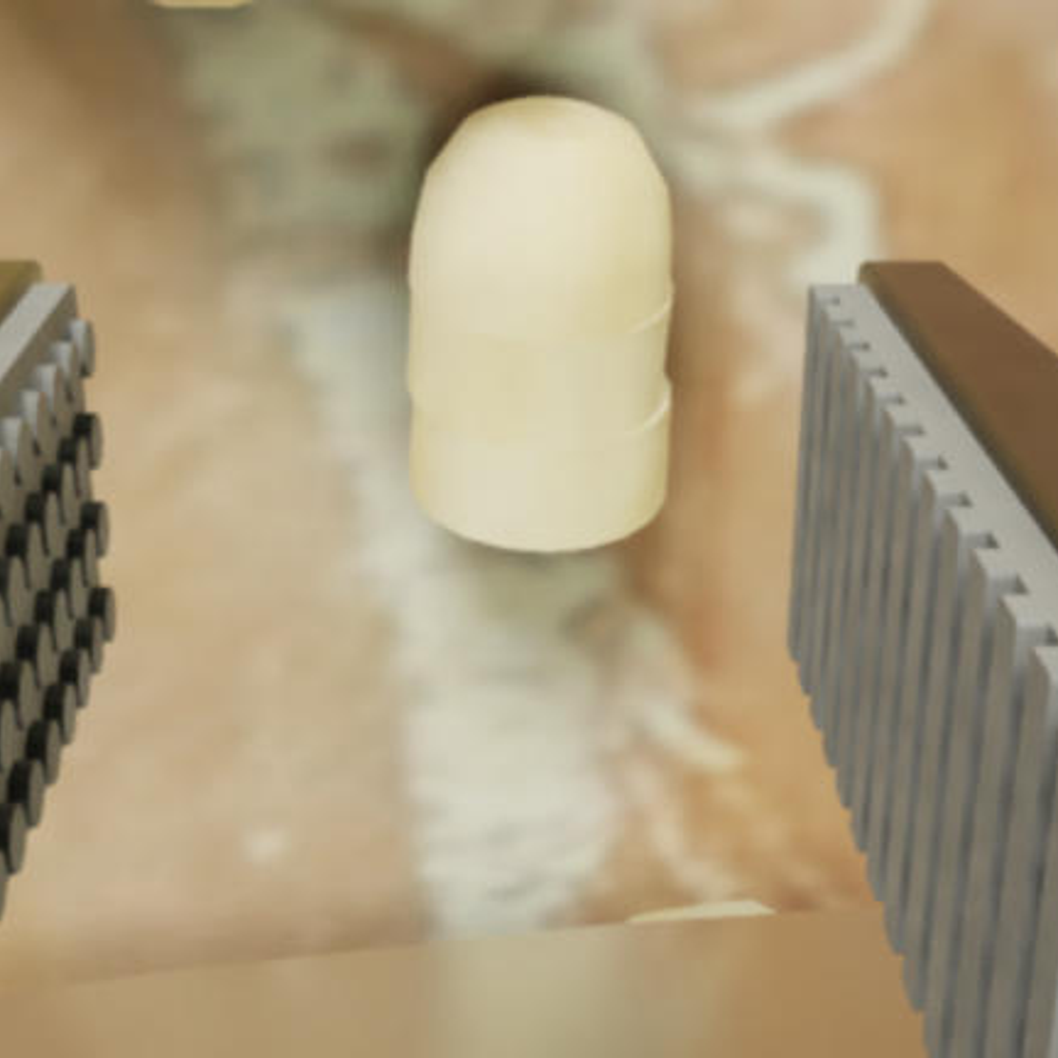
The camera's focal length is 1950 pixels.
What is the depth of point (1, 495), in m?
0.08
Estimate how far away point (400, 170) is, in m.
0.19
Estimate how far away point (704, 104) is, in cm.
18.8
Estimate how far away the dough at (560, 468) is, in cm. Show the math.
Actual size ≈ 2.5 cm
Opposite edges: (411, 487), (668, 456)
Apparent size = √((668 − 411)² + (487 − 456)²) = 259 px
Distance = focal length × actual size / apparent size = 1950 × 2.5 / 259 = 18.8 cm
